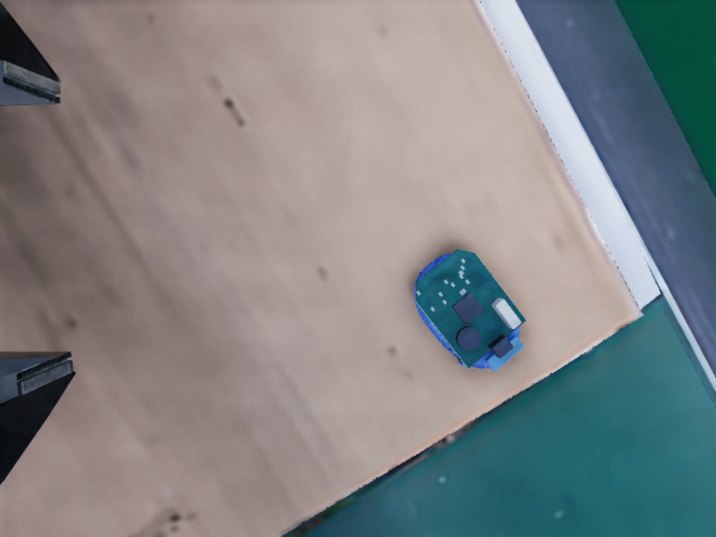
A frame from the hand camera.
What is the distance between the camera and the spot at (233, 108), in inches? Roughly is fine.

9

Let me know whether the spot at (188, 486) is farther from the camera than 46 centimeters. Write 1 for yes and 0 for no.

0

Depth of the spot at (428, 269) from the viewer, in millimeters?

241

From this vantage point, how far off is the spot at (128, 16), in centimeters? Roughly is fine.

23

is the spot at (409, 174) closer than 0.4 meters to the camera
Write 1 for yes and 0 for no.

1

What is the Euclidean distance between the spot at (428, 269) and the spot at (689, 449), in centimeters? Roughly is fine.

14

